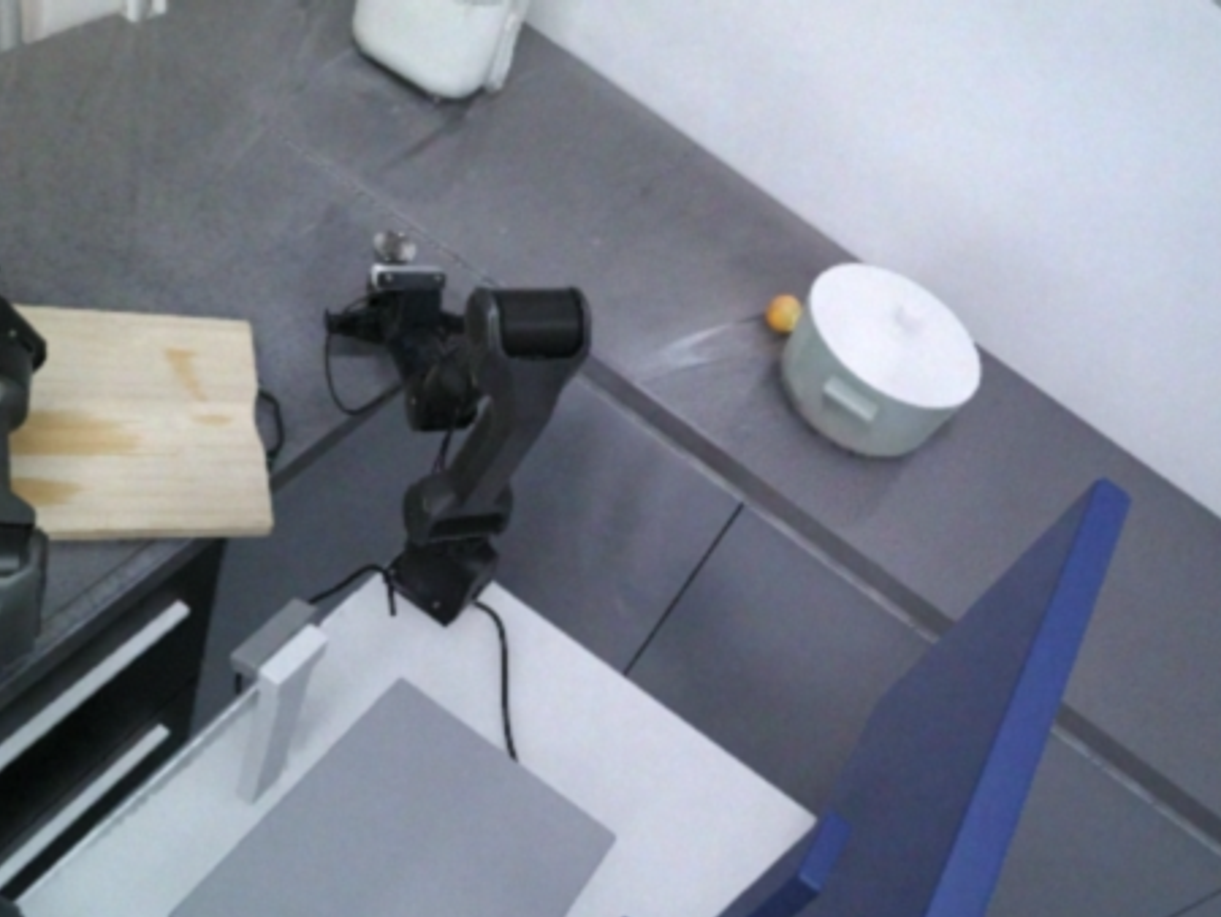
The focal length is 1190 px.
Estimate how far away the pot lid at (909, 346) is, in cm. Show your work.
Physical size ≈ 25.7 cm
Opposite edges: (816, 277), (971, 393)
Apparent size = √((971 - 816)² + (393 - 277)²) = 194 px
Depth = focal length × physical size / apparent size = 1190 × 25.7 / 194 = 157.6 cm
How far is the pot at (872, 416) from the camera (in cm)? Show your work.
Physical size ≈ 22.3 cm
Opposite edges: (786, 344), (927, 433)
Apparent size = √((927 - 786)² + (433 - 344)²) = 167 px
Depth = focal length × physical size / apparent size = 1190 × 22.3 / 167 = 158.9 cm
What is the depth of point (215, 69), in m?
1.555
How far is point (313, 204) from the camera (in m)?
1.479
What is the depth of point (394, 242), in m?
1.350
